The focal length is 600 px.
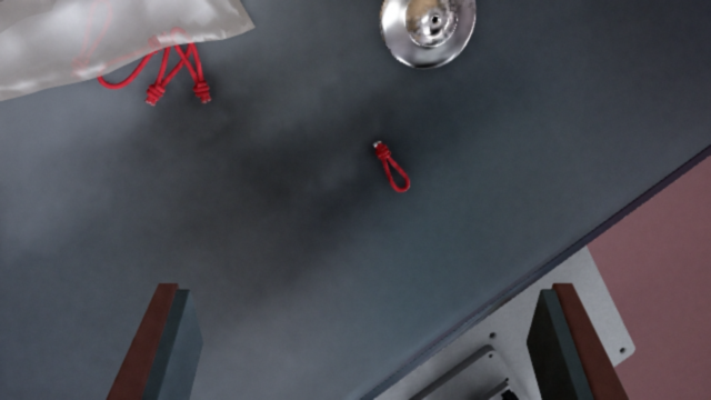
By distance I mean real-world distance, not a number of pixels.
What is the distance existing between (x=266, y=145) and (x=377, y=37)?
0.264 ft

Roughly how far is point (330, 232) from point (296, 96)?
0.272 ft

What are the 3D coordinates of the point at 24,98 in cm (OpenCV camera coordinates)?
(-15.2, -4.7, 27.6)

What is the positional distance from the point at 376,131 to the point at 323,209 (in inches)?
2.08

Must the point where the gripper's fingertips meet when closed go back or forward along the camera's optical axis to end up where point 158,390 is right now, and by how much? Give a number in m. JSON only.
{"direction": "back", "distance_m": 0.038}

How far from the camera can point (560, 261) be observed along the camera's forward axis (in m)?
0.402

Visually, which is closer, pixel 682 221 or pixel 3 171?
pixel 3 171

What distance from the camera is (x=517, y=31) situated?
330 mm

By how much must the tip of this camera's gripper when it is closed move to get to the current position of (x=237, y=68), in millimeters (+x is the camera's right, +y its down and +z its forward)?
(-61, -84, 145)

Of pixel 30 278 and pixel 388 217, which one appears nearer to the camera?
pixel 30 278

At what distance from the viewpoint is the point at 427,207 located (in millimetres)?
357

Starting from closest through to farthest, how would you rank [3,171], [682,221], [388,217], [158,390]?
[158,390] < [3,171] < [388,217] < [682,221]

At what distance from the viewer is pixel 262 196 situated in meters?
0.326

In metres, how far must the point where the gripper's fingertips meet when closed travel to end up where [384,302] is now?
0.229

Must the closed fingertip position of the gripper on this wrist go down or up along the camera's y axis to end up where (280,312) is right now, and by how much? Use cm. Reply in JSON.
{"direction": "down", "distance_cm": 4.9}

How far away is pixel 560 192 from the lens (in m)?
0.380

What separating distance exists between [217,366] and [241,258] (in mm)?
73

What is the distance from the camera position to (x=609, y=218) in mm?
400

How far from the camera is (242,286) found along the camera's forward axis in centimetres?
34.4

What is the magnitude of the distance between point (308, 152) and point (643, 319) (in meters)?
1.472

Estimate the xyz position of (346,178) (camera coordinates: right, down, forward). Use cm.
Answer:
(-0.5, -1.2, 33.5)

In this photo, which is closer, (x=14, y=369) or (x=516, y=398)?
(x=14, y=369)

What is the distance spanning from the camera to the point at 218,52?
0.291 meters

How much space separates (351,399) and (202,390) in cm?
9.8

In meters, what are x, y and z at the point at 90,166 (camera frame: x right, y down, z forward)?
(-0.131, -0.017, 0.295)

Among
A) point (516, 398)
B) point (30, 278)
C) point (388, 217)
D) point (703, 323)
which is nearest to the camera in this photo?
point (30, 278)

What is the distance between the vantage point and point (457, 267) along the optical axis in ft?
1.248
